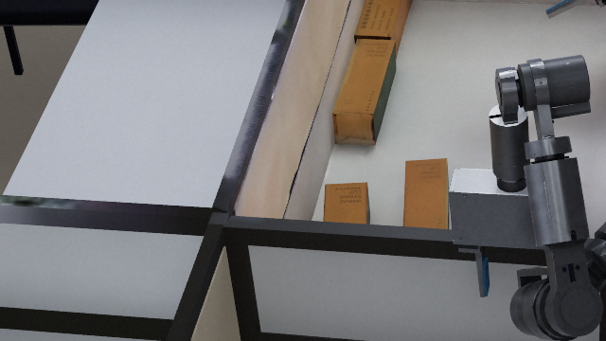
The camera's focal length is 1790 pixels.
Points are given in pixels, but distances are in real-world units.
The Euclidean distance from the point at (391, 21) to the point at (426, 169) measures 0.4 m.
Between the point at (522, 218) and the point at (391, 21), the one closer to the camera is the point at (522, 218).
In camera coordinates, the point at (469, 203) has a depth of 2.1 m.
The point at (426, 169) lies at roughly 2.8 m from the camera.
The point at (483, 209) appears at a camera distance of 2.1 m.
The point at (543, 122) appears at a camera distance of 2.0 m.
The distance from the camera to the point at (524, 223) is 2.1 m.
